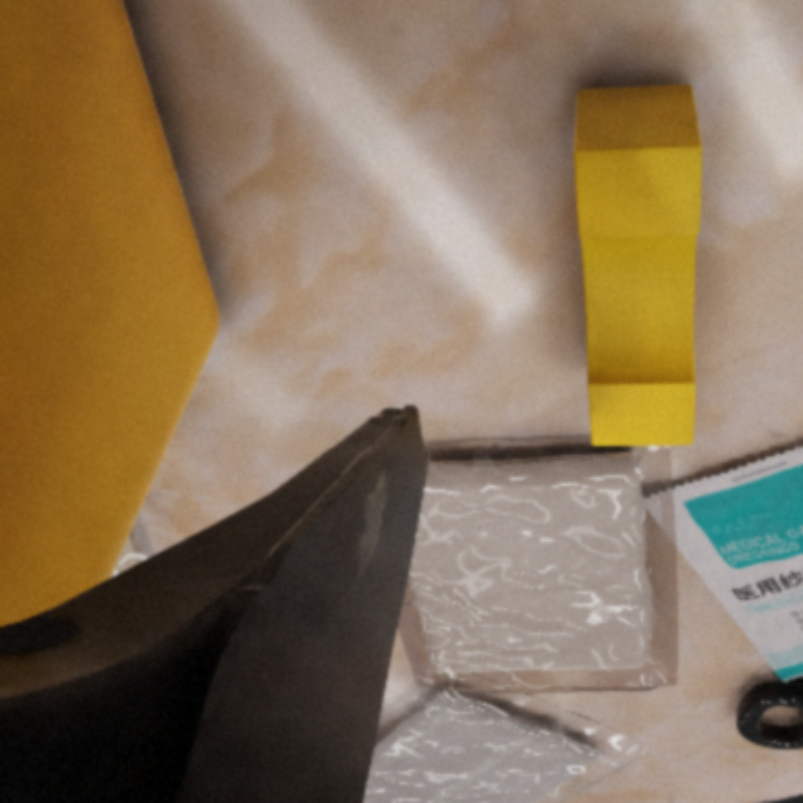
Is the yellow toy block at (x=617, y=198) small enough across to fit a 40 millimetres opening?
yes
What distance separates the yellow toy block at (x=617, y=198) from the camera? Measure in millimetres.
~180 millimetres
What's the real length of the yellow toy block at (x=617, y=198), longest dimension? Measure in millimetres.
~80 millimetres
